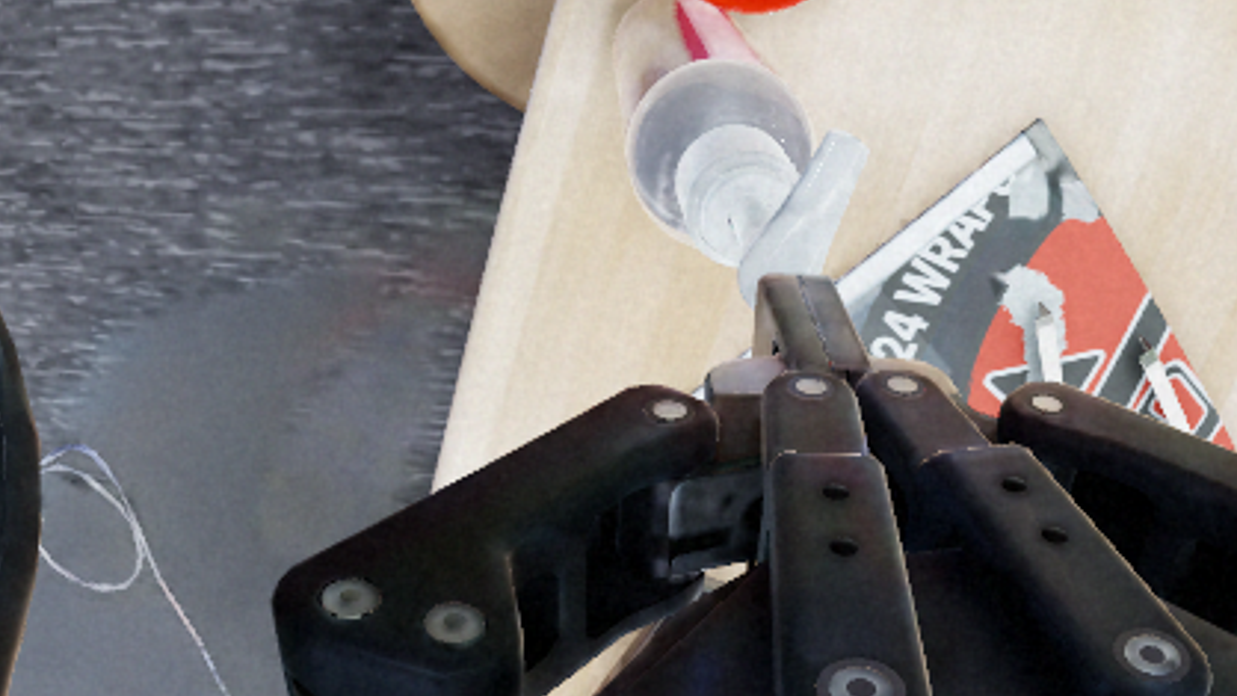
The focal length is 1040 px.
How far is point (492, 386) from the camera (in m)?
0.430
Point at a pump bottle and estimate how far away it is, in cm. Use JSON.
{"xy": [753, 196], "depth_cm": 21.4}
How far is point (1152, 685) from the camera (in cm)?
6.9
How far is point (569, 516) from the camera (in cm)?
10.4
